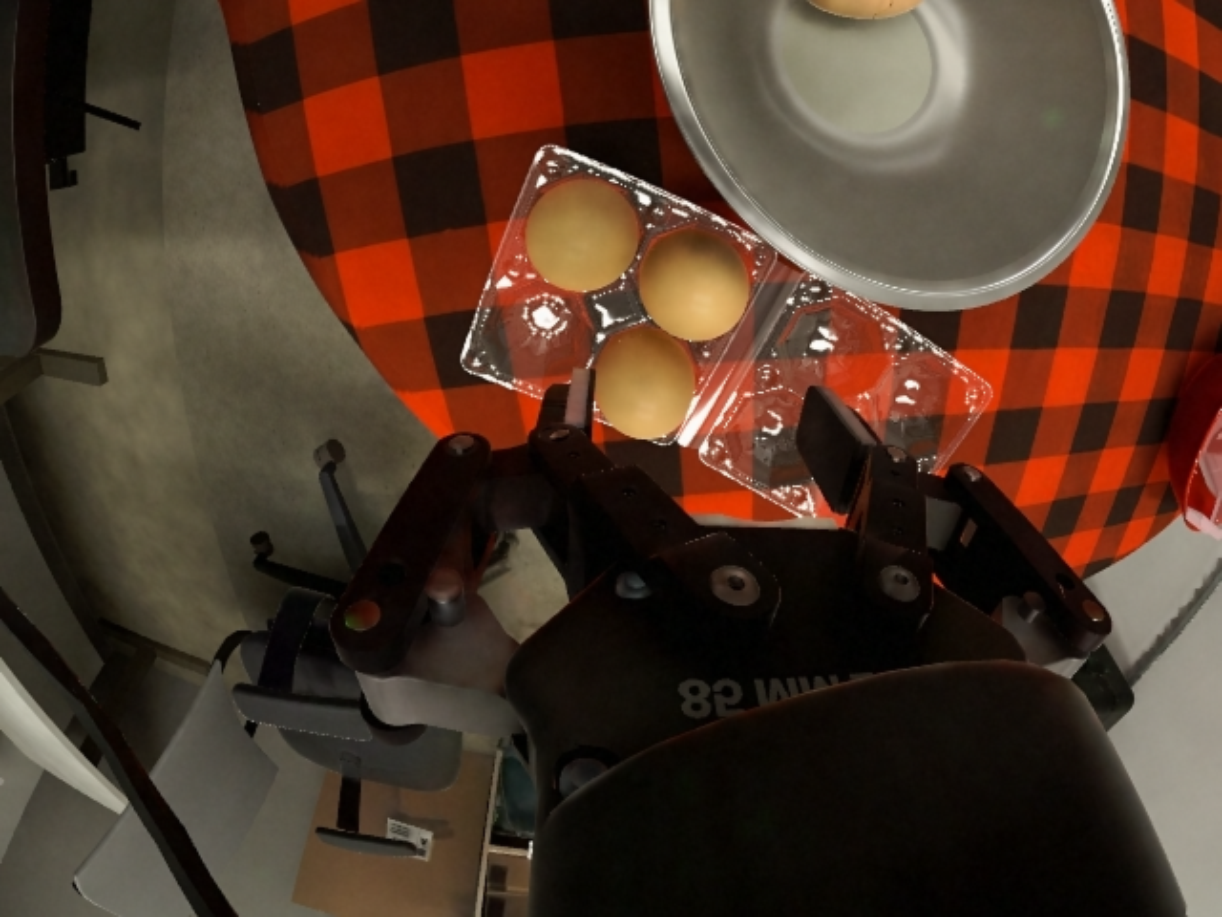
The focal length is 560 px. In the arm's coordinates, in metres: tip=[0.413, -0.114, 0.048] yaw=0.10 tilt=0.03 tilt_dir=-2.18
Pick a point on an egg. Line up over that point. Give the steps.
Egg: pixel (632, 396)
Where the gripper would land: (679, 337)
Gap right in the image ≈ -0.016 m
Gap up in the image ≈ -0.021 m
Image right, in the arm's axes = (cos(yaw), sin(yaw)) = (cos(0.10), sin(0.10)) = (0.995, 0.100)
Image up, in the arm's axes = (-sin(yaw), cos(yaw)) = (-0.100, 0.995)
Move = gap right · image right + gap up · image up = -0.016 · (0.995, 0.100) + (-0.021) · (-0.100, 0.995) = (-0.014, -0.022) m
Goal = tip + move = (0.413, -0.114) + (-0.014, -0.022) = (0.399, -0.136) m
Length of the move = √((-0.014)² + (-0.022)²) = 0.026 m
Lined up before moving (within 0.02 m)? 0.026 ≥ 0.02, so no
